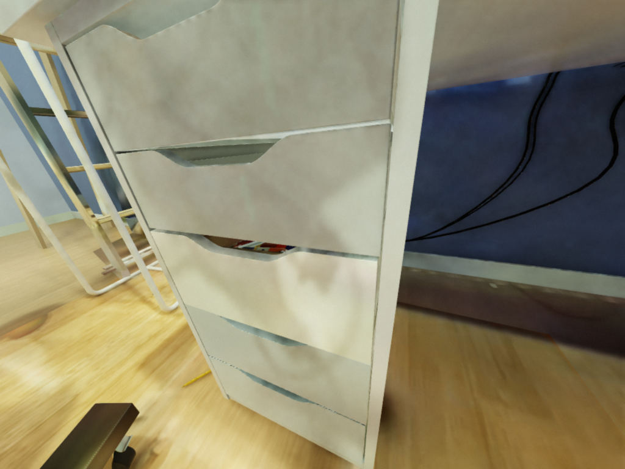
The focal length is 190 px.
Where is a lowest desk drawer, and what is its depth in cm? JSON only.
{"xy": [331, 429], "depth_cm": 33.7}
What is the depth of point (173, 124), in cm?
19.1
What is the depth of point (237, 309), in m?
0.29
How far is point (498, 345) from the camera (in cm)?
56.6
